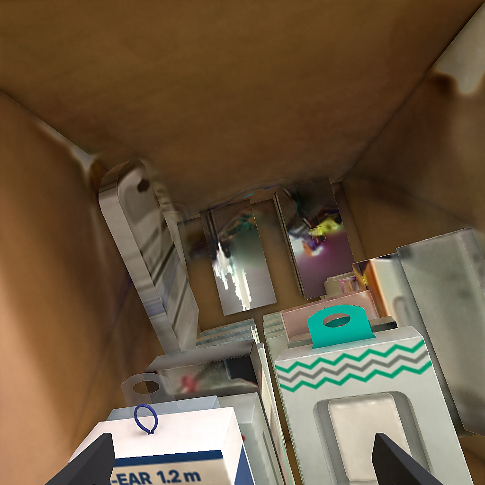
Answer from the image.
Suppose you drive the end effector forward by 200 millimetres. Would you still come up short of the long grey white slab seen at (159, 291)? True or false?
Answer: False.
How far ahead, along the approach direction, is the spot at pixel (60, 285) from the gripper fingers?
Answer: Approx. 88 millimetres.
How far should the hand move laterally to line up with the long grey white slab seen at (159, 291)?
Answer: Left: 69 millimetres.
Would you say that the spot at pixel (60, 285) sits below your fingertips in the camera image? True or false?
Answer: False.
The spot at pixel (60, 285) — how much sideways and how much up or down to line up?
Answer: Left: 117 millimetres, up: 26 millimetres.
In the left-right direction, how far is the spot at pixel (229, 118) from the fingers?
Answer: Left: 12 millimetres.
